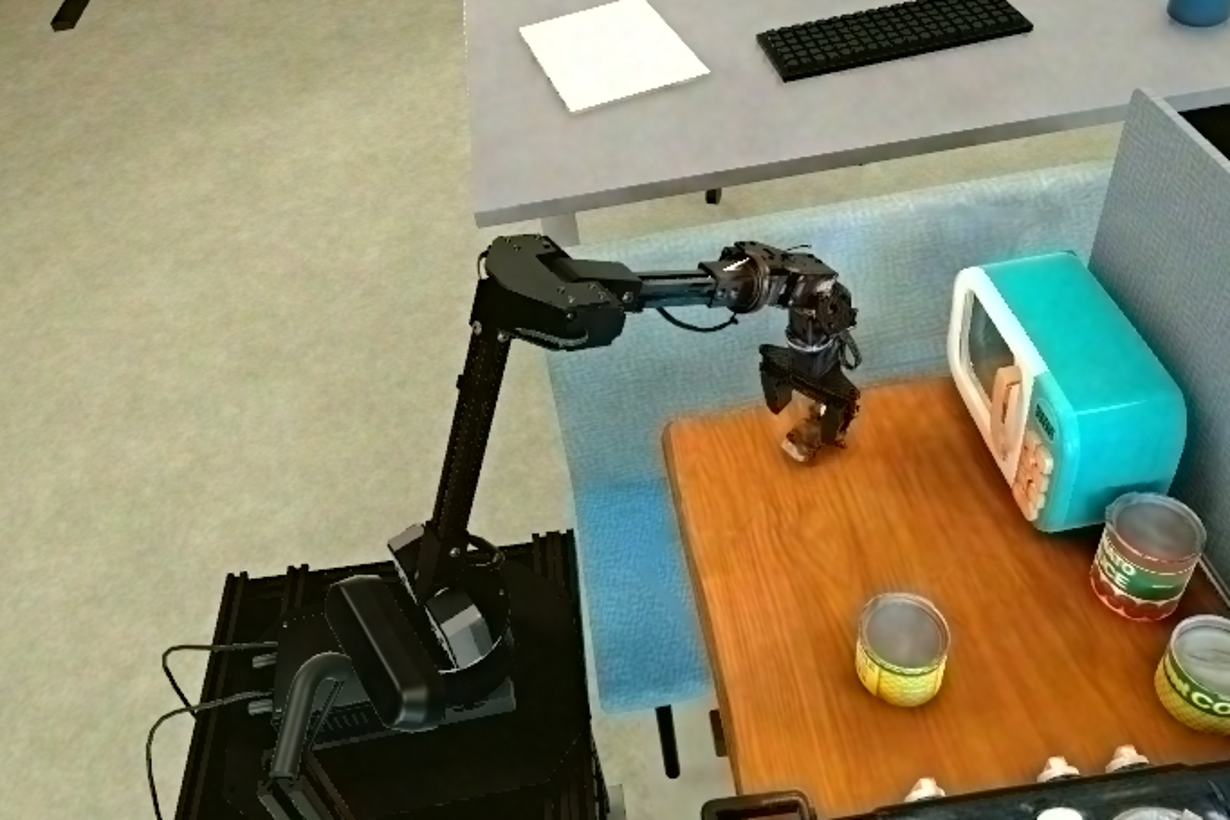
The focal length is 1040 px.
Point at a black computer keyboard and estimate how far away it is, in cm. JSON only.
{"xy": [789, 49], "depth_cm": 147.5}
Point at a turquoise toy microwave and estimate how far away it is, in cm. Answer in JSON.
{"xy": [1018, 359], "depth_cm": 86.9}
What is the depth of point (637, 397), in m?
1.168
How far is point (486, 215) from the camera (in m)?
1.326
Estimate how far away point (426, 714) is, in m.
0.480
